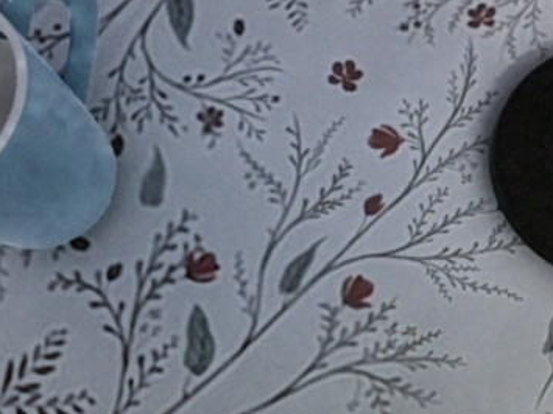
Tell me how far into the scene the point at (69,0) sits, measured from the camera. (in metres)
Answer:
0.303 m
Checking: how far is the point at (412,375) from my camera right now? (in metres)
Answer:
0.316 m
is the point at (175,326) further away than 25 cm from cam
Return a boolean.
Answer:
true
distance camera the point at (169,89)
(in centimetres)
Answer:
37.2 cm
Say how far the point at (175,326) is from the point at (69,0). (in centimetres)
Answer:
15.1 cm
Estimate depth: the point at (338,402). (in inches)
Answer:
12.5 in
